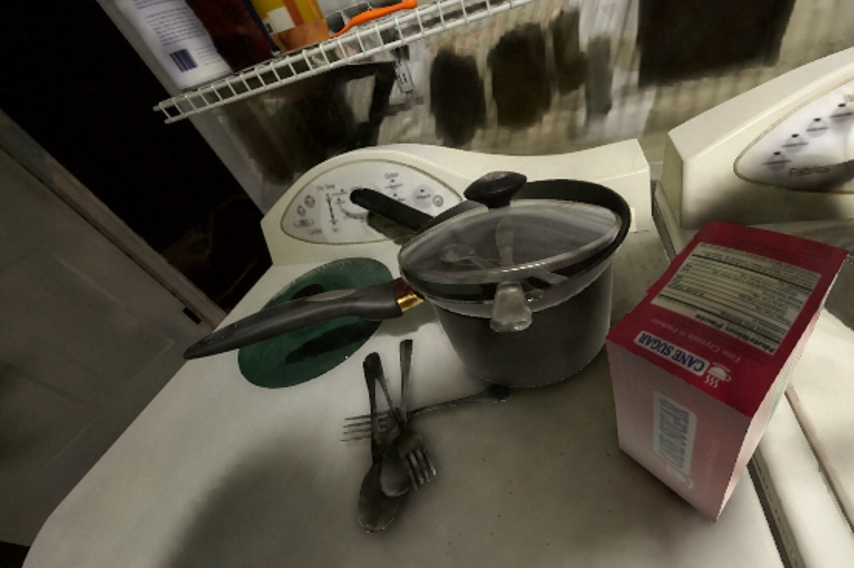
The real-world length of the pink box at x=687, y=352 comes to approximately eighteen centimetres.
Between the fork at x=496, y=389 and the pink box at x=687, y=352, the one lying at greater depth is the fork.
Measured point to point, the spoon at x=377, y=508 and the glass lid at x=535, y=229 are twenty-seven centimetres apart.
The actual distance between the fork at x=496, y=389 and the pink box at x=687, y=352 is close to twenty-one centimetres.
